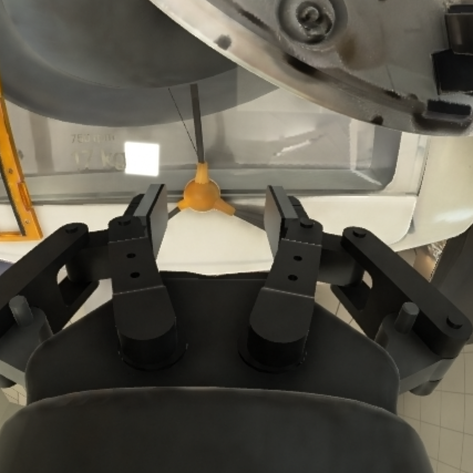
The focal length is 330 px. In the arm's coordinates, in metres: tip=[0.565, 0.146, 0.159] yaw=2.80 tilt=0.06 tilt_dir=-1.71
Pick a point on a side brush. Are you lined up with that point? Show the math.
Side brush: at (207, 194)
Going straight down, the gripper lands at: (218, 164)
Offset right in the image: about -0.007 m
Offset up in the image: about -0.019 m
Image right, in the arm's axes = (cos(yaw), sin(yaw)) = (cos(2.80), sin(2.80)) = (-0.942, 0.335)
Image up, in the arm's axes = (-sin(yaw), cos(yaw)) = (-0.335, -0.942)
Move = offset right * image right + offset up * image up = -0.007 * (-0.942, 0.335) + (-0.019) * (-0.335, -0.942) = (0.013, 0.016) m
New position = tip + move = (0.565, 0.146) + (0.013, 0.016) = (0.578, 0.162) m
Distance to move = sqrt(0.013^2 + 0.016^2) = 0.021 m
Lined up (within 0.02 m)? 0.021 >= 0.02, so no
